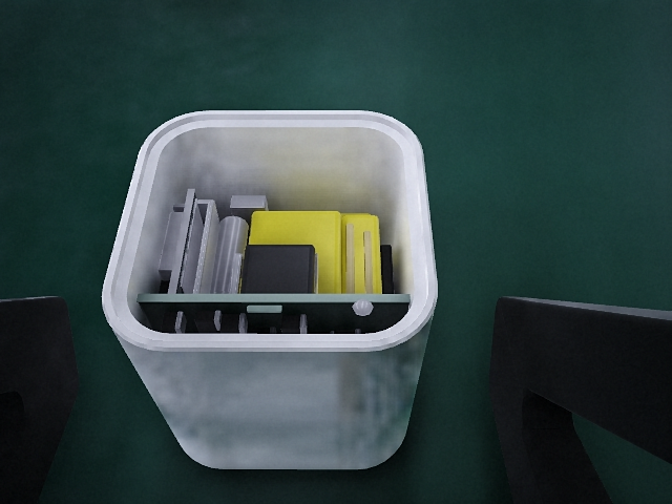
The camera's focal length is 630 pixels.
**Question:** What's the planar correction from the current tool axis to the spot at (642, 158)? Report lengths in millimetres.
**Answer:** It's 72mm to the right and 14mm up.

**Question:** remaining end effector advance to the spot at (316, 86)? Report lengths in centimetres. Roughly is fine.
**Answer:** I'd say 8cm.

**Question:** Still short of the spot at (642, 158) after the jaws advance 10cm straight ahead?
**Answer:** Nope

